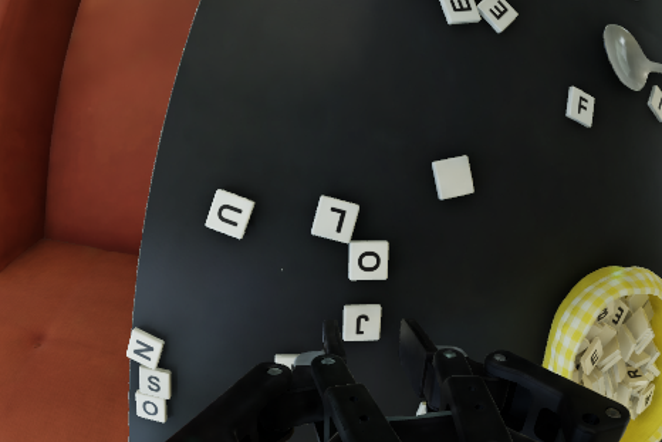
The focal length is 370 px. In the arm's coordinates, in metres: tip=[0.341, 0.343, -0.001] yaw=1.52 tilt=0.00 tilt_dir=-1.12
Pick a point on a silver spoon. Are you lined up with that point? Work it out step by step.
Silver spoon: pixel (627, 68)
Spot straight below the gripper: (363, 326)
Gap right in the image ≈ 0.177 m
Gap up in the image ≈ 0.156 m
Image right, in the arm's axes = (cos(yaw), sin(yaw)) = (cos(1.52), sin(1.52)) = (0.051, 0.999)
Image up, in the arm's axes = (-sin(yaw), cos(yaw)) = (-0.999, 0.051)
Move = gap right × image right + gap up × image up = 0.177 × (0.051, 0.999) + 0.156 × (-0.999, 0.051) = (-0.147, 0.185) m
Target = tip + move = (0.341, 0.343) + (-0.147, 0.185) = (0.194, 0.528) m
Length of the move = √((-0.147)² + 0.185²) = 0.236 m
Lined up (within 0.02 m)? 0.236 ≥ 0.02, so no
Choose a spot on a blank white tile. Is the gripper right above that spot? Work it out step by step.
Blank white tile: pixel (449, 174)
Spot straight below the gripper: (363, 326)
Gap right in the image ≈ 0.040 m
Gap up in the image ≈ 0.076 m
Image right, in the arm's axes = (cos(yaw), sin(yaw)) = (cos(1.52), sin(1.52)) = (0.051, 0.999)
Image up, in the arm's axes = (-sin(yaw), cos(yaw)) = (-0.999, 0.051)
Move = gap right × image right + gap up × image up = 0.040 × (0.051, 0.999) + 0.076 × (-0.999, 0.051) = (-0.074, 0.044) m
Target = tip + move = (0.341, 0.343) + (-0.074, 0.044) = (0.267, 0.387) m
Length of the move = √((-0.074)² + 0.044²) = 0.086 m
Lined up (within 0.02 m)? 0.086 ≥ 0.02, so no
